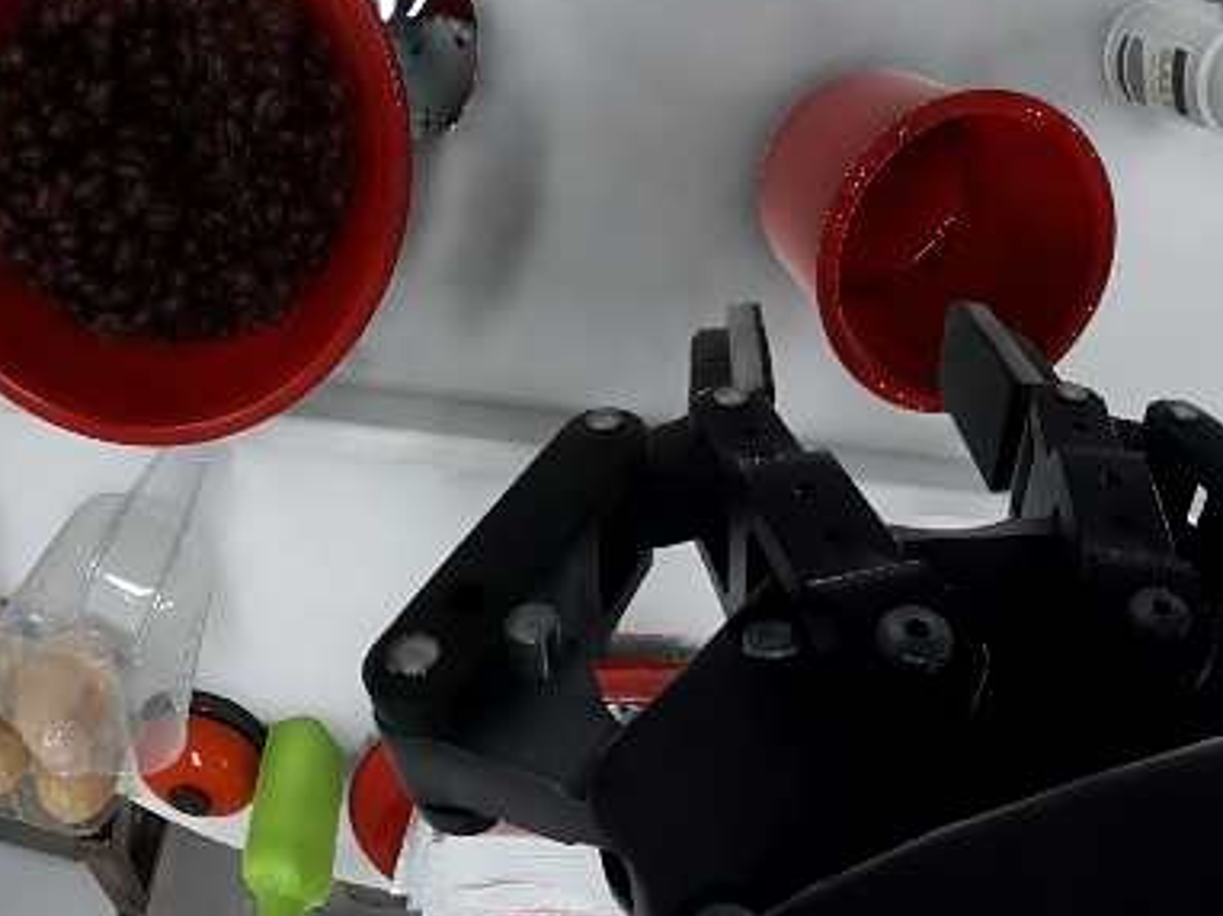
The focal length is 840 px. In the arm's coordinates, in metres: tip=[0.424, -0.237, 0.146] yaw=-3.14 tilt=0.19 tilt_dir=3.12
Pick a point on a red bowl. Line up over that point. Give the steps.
Red bowl: at (209, 376)
Where the gripper would land: (717, 190)
Error right in the picture ≈ -0.164 m
Error up in the picture ≈ -0.028 m
Picture right, in the arm's axes = (cos(yaw), sin(yaw)) = (cos(-3.14), sin(-3.14)) = (-1.000, -0.002)
Picture up, in the arm's axes = (-sin(yaw), cos(yaw)) = (0.002, -1.000)
Move = error right × picture right + error up × picture up = -0.164 × (-1.000, -0.002) + (-0.028) × (0.002, -1.000) = (0.164, 0.028) m
Target = tip + move = (0.424, -0.237) + (0.164, 0.028) = (0.588, -0.209) m
Length of the move = √(0.164² + 0.028²) = 0.166 m
Lined up before moving (within 0.02 m)? 0.166 ≥ 0.02, so no
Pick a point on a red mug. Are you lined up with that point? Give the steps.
Red mug: at (994, 180)
Where the gripper would land: (717, 190)
Error right in the picture ≈ 0.091 m
Error up in the picture ≈ 0.006 m
Picture right, in the arm's axes = (cos(yaw), sin(yaw)) = (cos(-3.14), sin(-3.14)) = (-1.000, -0.002)
Picture up, in the arm's axes = (-sin(yaw), cos(yaw)) = (0.002, -1.000)
Move = error right × picture right + error up × picture up = 0.091 × (-1.000, -0.002) + 0.006 × (0.002, -1.000) = (-0.091, -0.006) m
Target = tip + move = (0.424, -0.237) + (-0.091, -0.006) = (0.333, -0.243) m
Length of the move = √((-0.091)² + (-0.006)²) = 0.091 m
Lined up (within 0.02 m)? 0.091 ≥ 0.02, so no
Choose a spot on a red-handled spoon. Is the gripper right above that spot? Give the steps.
Red-handled spoon: at (446, 52)
Where the gripper would land: (717, 190)
Error right in the picture ≈ -0.082 m
Error up in the picture ≈ 0.052 m
Picture right, in the arm's axes = (cos(yaw), sin(yaw)) = (cos(-3.14), sin(-3.14)) = (-1.000, -0.002)
Picture up, in the arm's axes = (-sin(yaw), cos(yaw)) = (0.002, -1.000)
Move = error right × picture right + error up × picture up = -0.082 × (-1.000, -0.002) + 0.052 × (0.002, -1.000) = (0.082, -0.052) m
Target = tip + move = (0.424, -0.237) + (0.082, -0.052) = (0.506, -0.289) m
Length of the move = √(0.082² + (-0.052)²) = 0.097 m
Lined up (within 0.02 m)? 0.097 ≥ 0.02, so no
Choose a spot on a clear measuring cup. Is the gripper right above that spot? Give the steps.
Clear measuring cup: at (46, 654)
Where the gripper would land: (717, 190)
Error right in the picture ≈ -0.276 m
Error up in the picture ≈ -0.132 m
Picture right, in the arm's axes = (cos(yaw), sin(yaw)) = (cos(-3.14), sin(-3.14)) = (-1.000, -0.002)
Picture up, in the arm's axes = (-sin(yaw), cos(yaw)) = (0.002, -1.000)
Move = error right × picture right + error up × picture up = -0.276 × (-1.000, -0.002) + (-0.132) × (0.002, -1.000) = (0.276, 0.133) m
Target = tip + move = (0.424, -0.237) + (0.276, 0.133) = (0.700, -0.104) m
Length of the move = √(0.276² + 0.133²) = 0.306 m
Lined up (within 0.02 m)? 0.306 ≥ 0.02, so no
